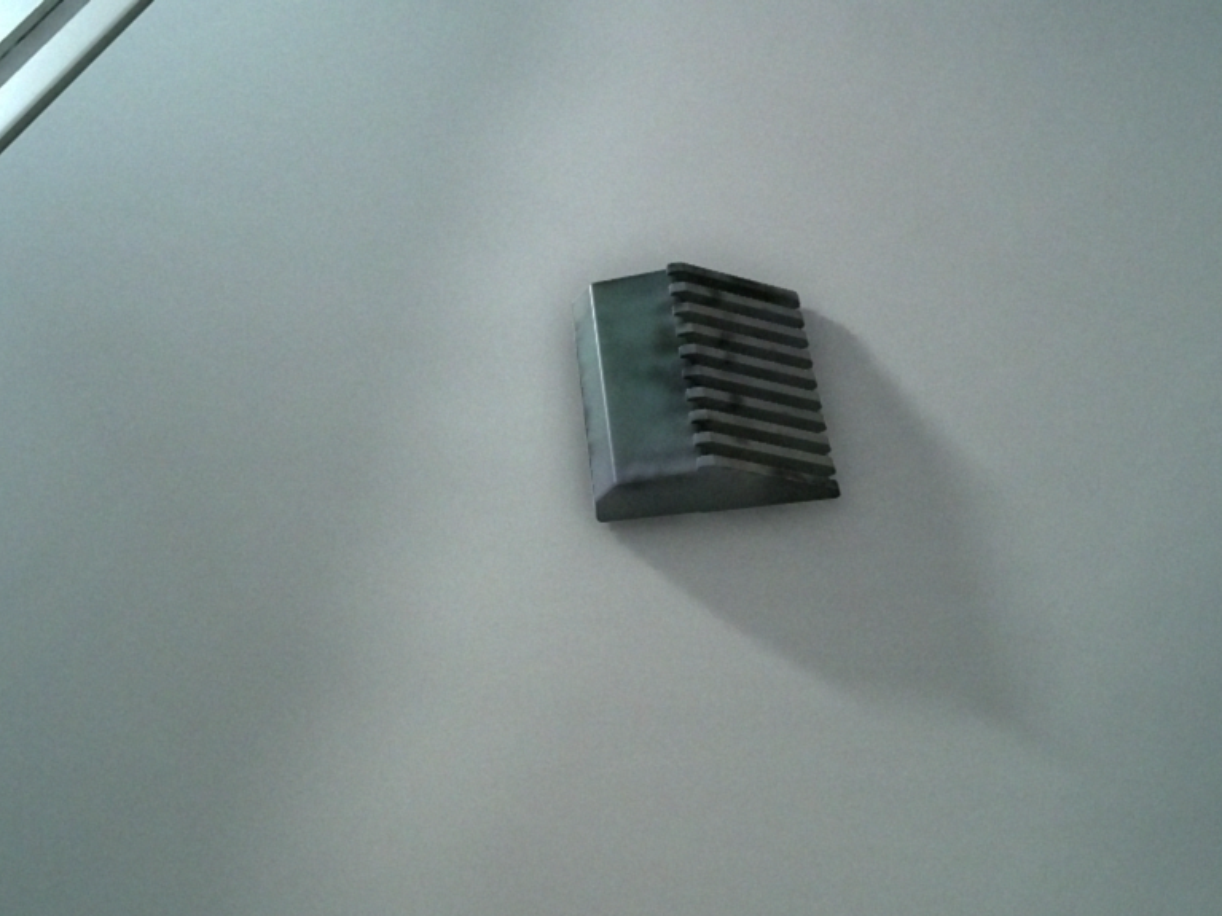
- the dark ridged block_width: 0.04 meters
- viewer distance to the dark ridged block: 0.31 meters
